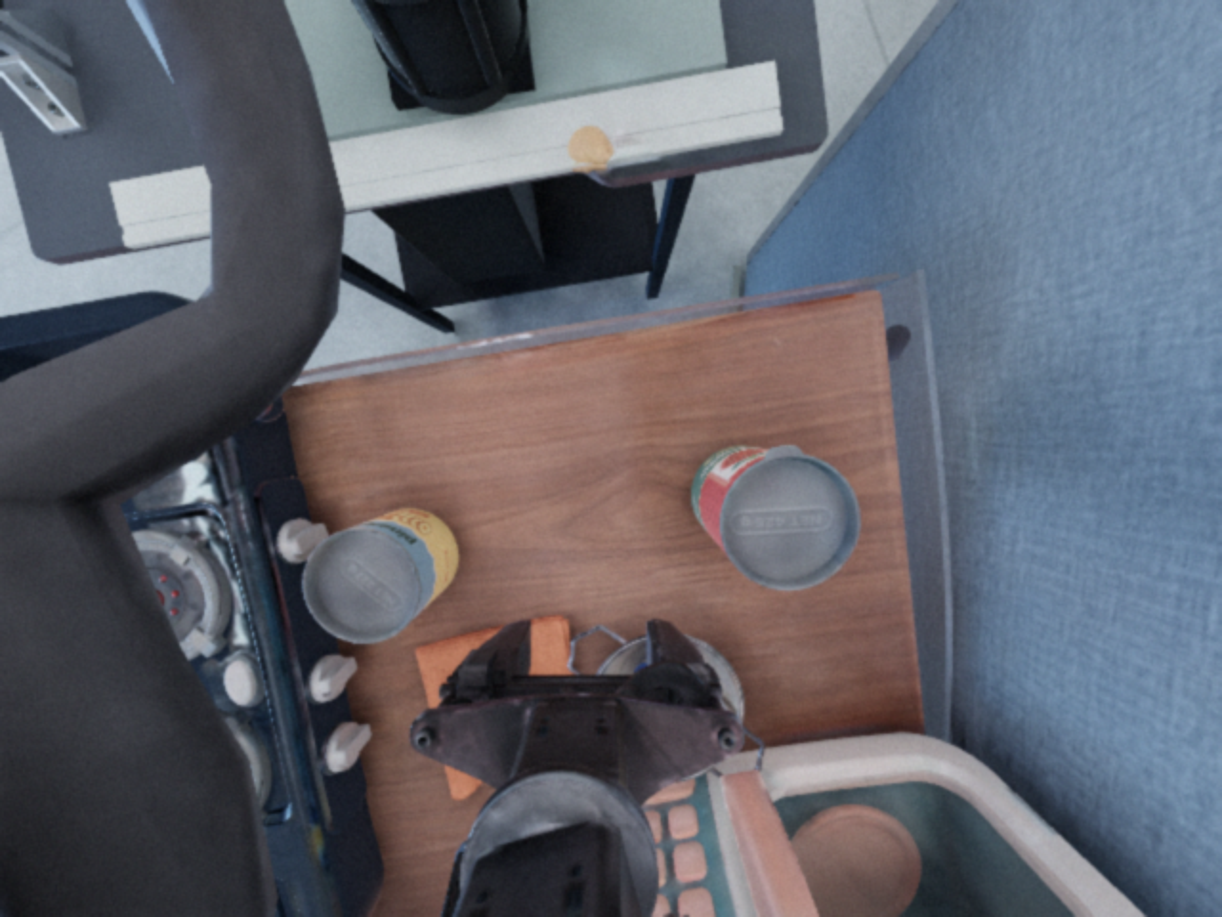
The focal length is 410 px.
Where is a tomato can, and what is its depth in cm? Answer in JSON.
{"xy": [789, 526], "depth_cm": 20.1}
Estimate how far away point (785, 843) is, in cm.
20.7
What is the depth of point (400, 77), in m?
0.240
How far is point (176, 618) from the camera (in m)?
0.239
